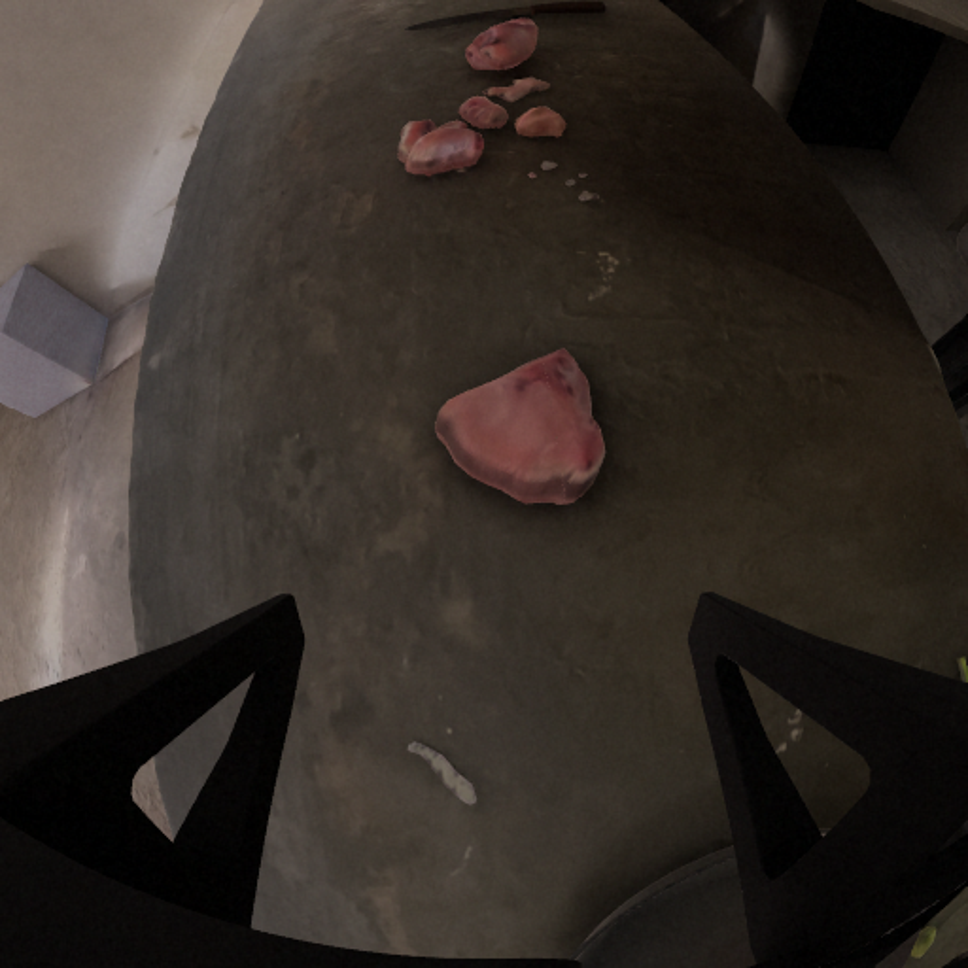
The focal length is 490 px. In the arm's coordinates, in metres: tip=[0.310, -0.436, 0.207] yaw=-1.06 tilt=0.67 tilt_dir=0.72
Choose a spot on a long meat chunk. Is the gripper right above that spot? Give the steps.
Long meat chunk: pixel (435, 155)
Spot straight below the gripper: (540, 606)
Error right in the picture ≈ -0.072 m
Error up in the picture ≈ 0.362 m
Picture right, in the arm's axes = (cos(yaw), sin(yaw)) = (cos(-1.06), sin(-1.06)) = (0.489, -0.872)
Picture up, in the arm's axes = (-sin(yaw), cos(yaw)) = (0.872, 0.489)
Move = error right × picture right + error up × picture up = -0.072 × (0.489, -0.872) + 0.362 × (0.872, 0.489) = (0.280, 0.240) m
Target = tip + move = (0.310, -0.436) + (0.280, 0.240) = (0.590, -0.196) m
Distance to move = √(0.280² + 0.240²) = 0.369 m
Lined up (within 0.02 m)? 0.369 ≥ 0.02, so no
